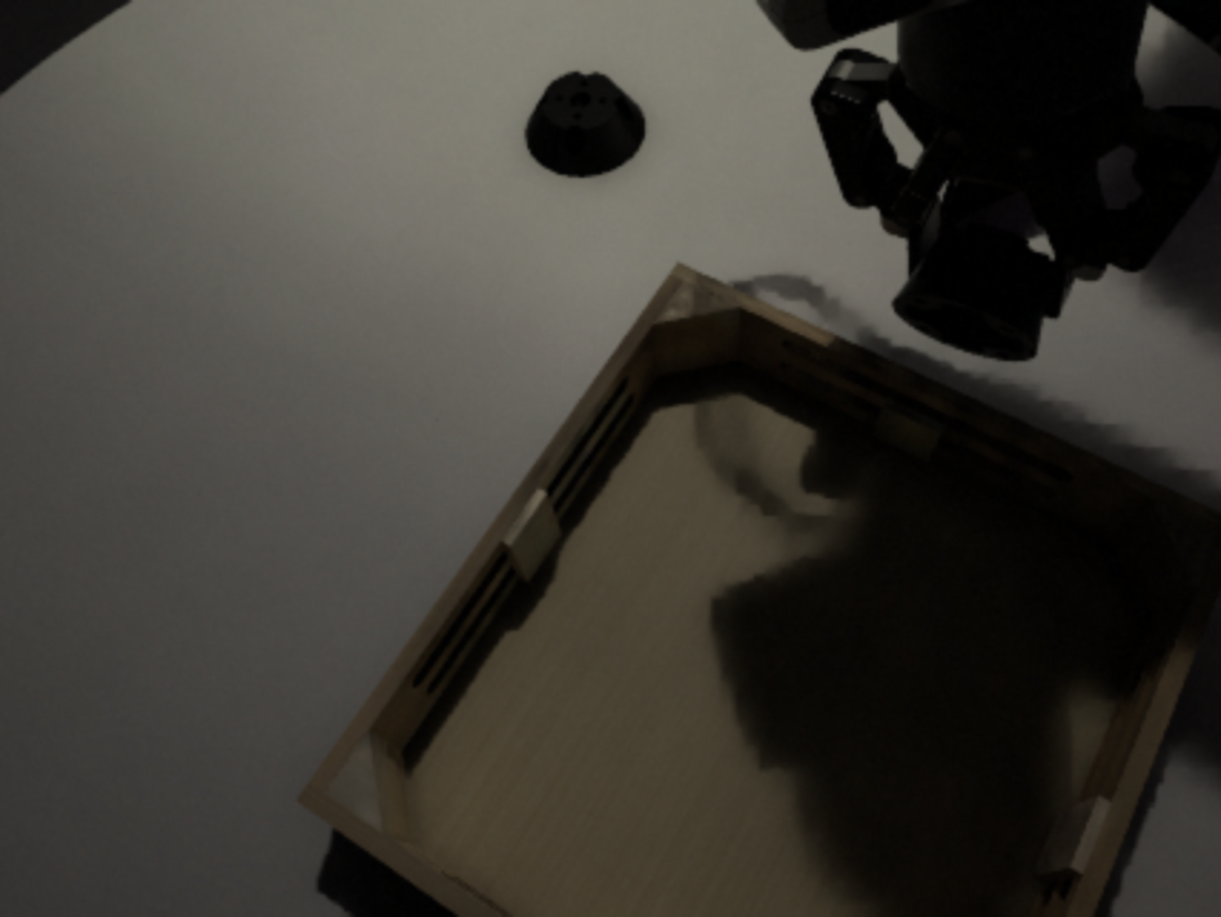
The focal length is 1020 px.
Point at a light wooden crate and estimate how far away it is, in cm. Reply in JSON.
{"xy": [984, 611], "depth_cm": 47.5}
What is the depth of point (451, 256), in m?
0.587
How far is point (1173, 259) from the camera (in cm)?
55.5
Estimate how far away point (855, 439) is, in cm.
51.7
